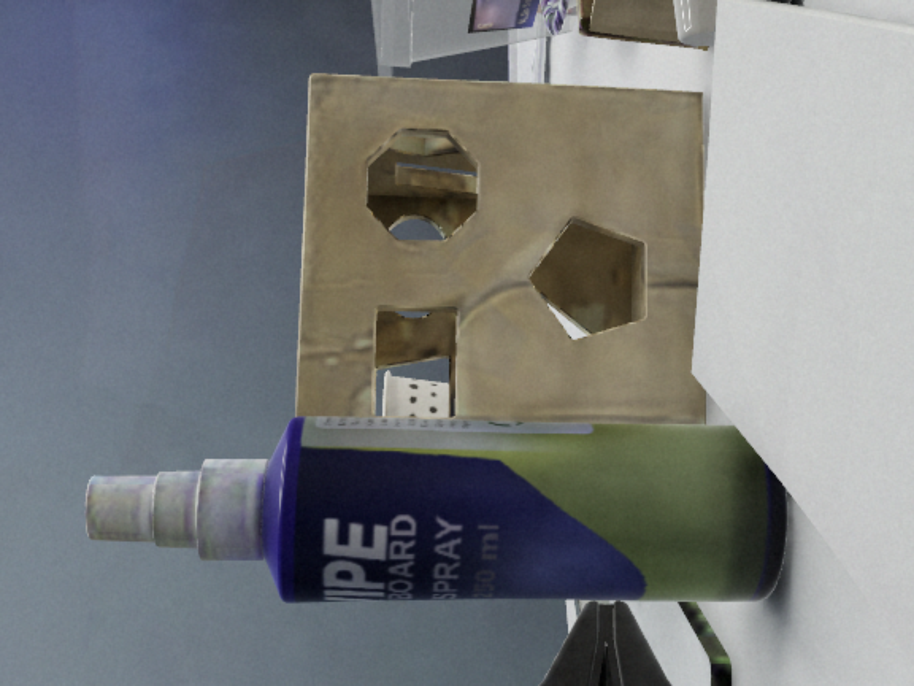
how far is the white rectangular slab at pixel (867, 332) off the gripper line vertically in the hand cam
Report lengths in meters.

Around 0.027 m up, I think.

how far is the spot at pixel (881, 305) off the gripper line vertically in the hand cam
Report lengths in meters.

Around 0.033 m up, I think.

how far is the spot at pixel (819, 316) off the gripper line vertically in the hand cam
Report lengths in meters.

Around 0.025 m up, I think.

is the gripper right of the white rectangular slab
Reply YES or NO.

NO

